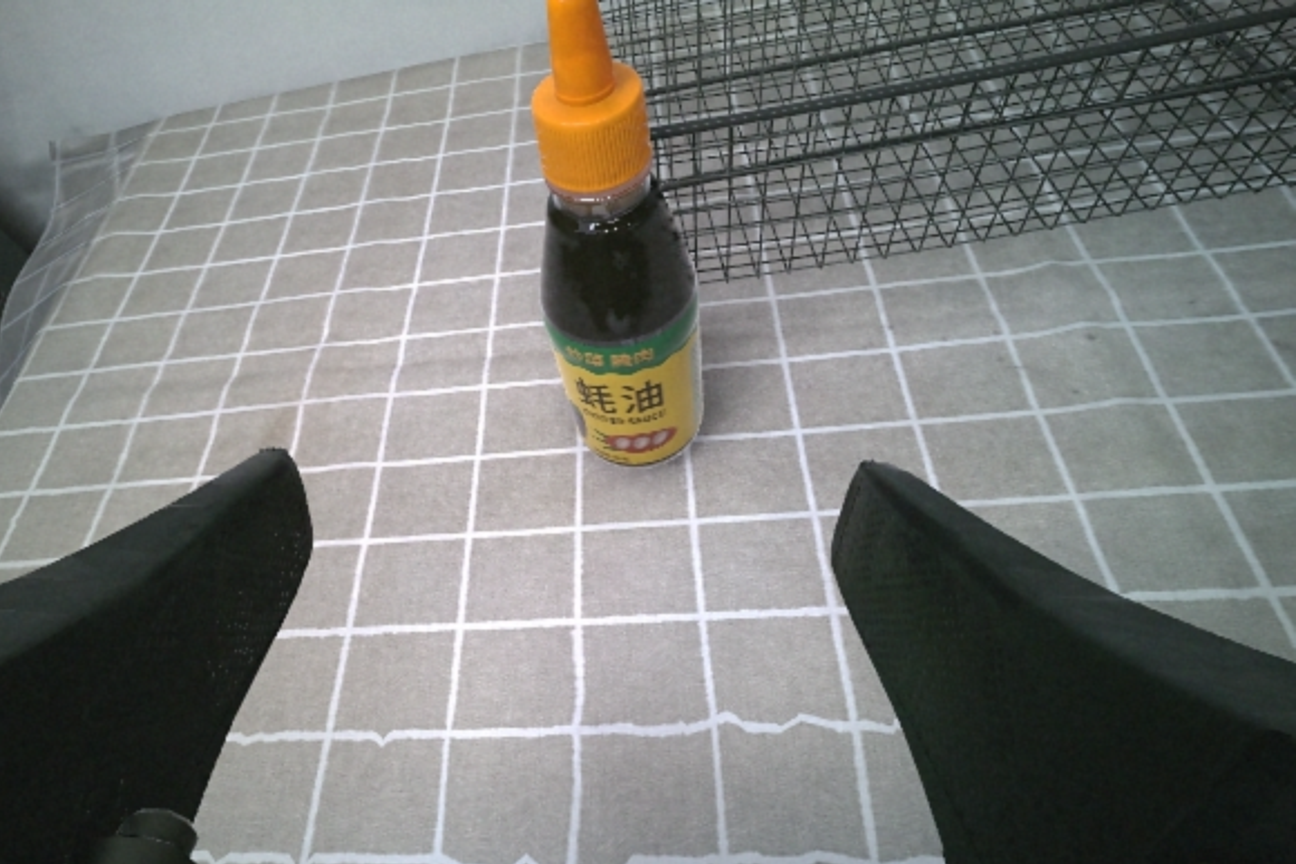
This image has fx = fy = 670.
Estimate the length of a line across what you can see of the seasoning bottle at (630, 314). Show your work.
True size ≈ 5.2 cm
Endpoints: (547, 330), (699, 302)
Size in the image = √((699 − 547)² + (330 − 302)²) = 155 px
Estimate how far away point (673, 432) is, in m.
0.27
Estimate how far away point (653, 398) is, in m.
0.24
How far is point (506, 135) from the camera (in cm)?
43.9
